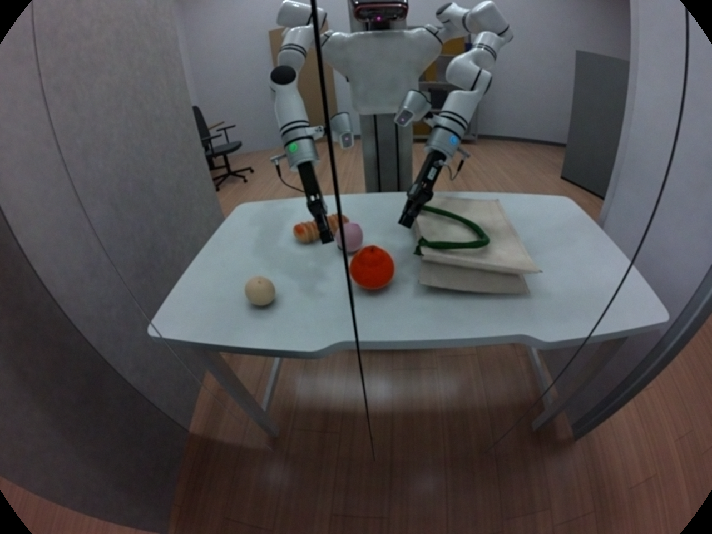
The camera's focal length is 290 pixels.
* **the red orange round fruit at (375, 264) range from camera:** 20.2 inches
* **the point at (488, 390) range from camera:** 42.1 inches
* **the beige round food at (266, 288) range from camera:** 20.6 inches
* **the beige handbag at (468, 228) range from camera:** 23.9 inches
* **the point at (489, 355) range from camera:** 47.5 inches
